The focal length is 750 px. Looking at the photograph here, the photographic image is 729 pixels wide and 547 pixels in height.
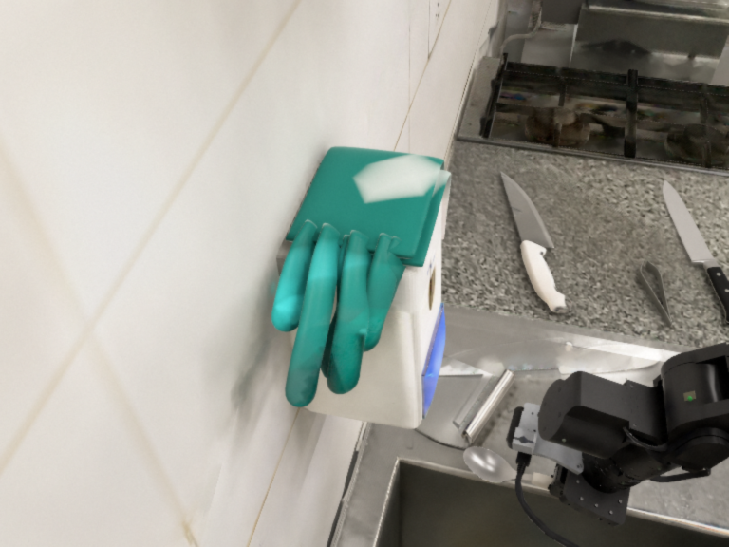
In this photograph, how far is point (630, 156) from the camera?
126.2 cm

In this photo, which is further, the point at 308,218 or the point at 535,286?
the point at 535,286

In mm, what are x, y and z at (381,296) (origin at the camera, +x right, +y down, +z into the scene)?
(10, 14, 465)

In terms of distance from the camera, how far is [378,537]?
0.840 m

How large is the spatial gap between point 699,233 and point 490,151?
0.365 m

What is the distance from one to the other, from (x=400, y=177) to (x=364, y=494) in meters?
0.483

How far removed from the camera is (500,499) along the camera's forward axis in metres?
0.905

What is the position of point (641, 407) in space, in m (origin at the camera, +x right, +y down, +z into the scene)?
(0.239, 0.116, 0.648)

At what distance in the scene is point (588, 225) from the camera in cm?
116.8

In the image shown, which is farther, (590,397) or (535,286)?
(535,286)

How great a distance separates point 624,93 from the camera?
138.9 cm

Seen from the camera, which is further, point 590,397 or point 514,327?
point 514,327

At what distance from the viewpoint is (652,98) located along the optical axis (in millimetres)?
1382

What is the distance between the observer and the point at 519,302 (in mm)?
1065

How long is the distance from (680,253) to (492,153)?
355 mm

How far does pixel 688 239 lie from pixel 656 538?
1.524ft

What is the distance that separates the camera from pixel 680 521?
2.761 feet
